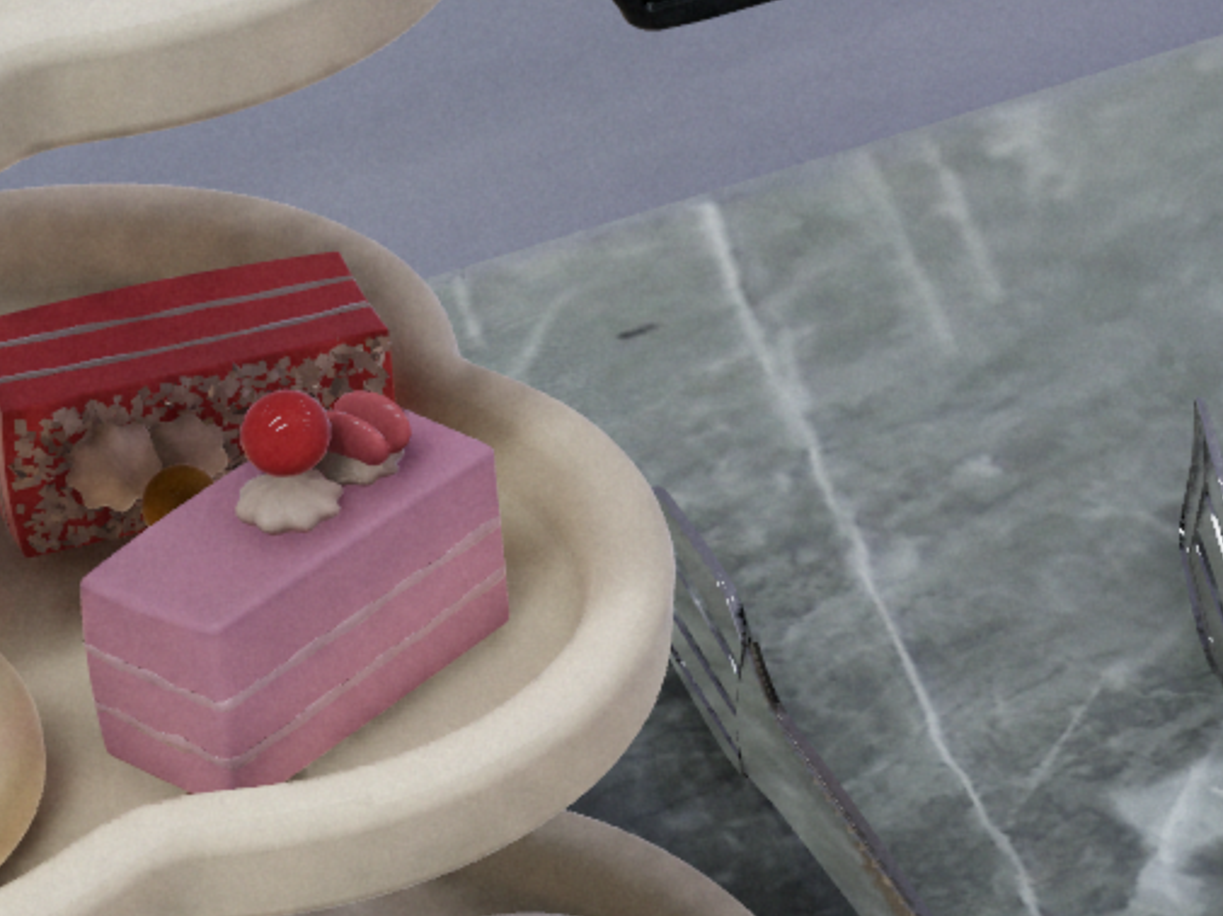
The pink cake slice seen at column 303, row 539 length?
a: 2.9 cm
b: 7.2 cm
c: 4.5 cm
b
gripper aperture needed for the pink cake slice seen at column 303, row 539?
a: 2.8 cm
b: 4.3 cm
b
depth from camera for the pink cake slice seen at column 303, row 539
a: 96.0 cm
b: 58.0 cm
c: 159.1 cm
d: 35.0 cm
b
